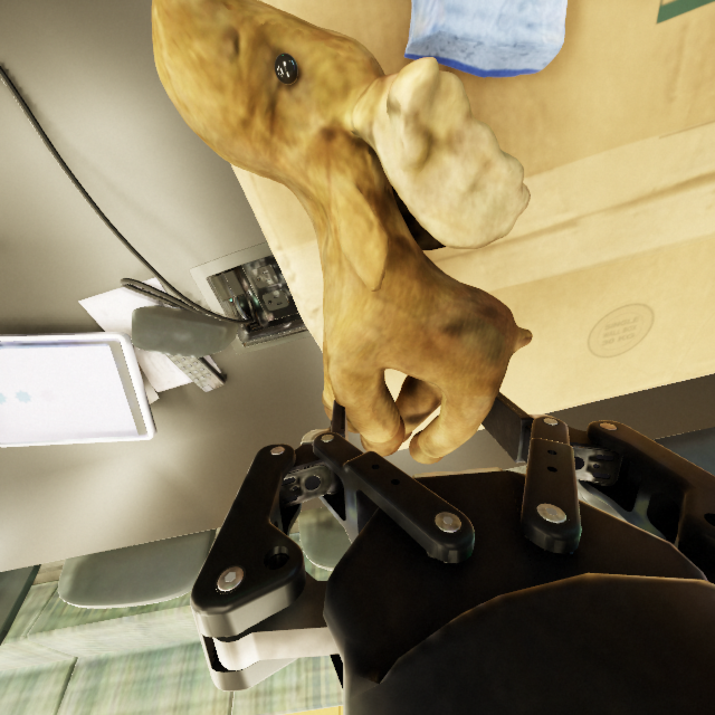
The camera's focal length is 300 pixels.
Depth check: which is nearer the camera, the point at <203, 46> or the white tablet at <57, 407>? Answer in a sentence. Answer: Of the point at <203, 46> and the white tablet at <57, 407>, the shallower in depth is the point at <203, 46>.
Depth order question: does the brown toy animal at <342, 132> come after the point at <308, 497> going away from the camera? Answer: no
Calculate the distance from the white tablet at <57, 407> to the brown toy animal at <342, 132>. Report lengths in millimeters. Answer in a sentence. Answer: From the white tablet at <57, 407> to the brown toy animal at <342, 132> it is 651 millimeters.
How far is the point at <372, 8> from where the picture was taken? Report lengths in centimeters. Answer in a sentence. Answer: The point at <372, 8> appears at a camera distance of 13.3 centimeters.
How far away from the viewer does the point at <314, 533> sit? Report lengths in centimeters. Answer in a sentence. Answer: Measured from the camera, the point at <314, 533> is 86.9 centimeters away.
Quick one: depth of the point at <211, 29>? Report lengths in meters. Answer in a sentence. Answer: The point at <211, 29> appears at a camera distance of 0.070 meters.
